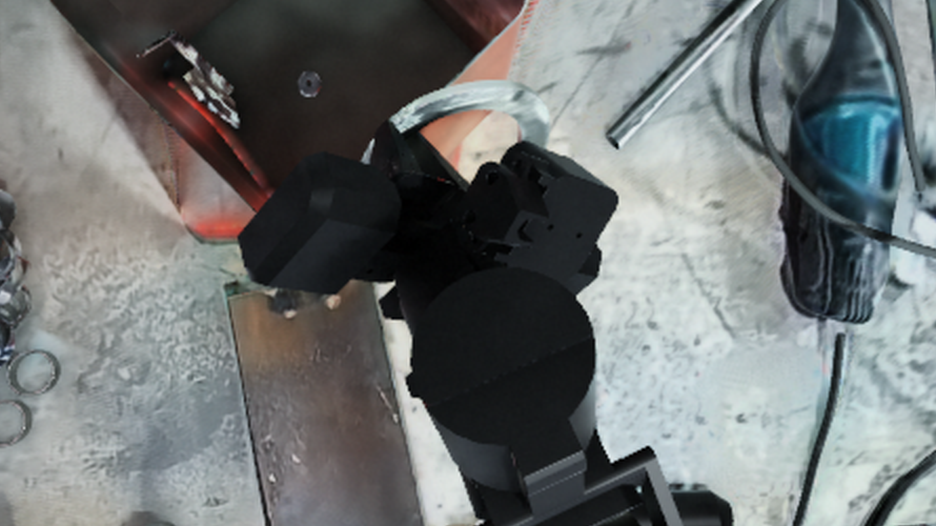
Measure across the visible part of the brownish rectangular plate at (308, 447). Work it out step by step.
Actual size ≈ 12.7 cm
Edges: (252, 455), (405, 424)
Apparent size = √((405 − 252)² + (455 − 424)²) = 156 px
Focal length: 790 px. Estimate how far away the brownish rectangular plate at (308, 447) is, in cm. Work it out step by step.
Depth = focal length × actual size ÷ apparent size = 790 × 12.7 ÷ 156 = 64.3 cm
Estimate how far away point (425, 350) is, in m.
0.242
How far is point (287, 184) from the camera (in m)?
0.310
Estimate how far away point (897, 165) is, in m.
0.725
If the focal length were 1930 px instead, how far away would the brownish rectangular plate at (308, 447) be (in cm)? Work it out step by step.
Depth = focal length × actual size ÷ apparent size = 1930 × 12.7 ÷ 156 = 157.1 cm
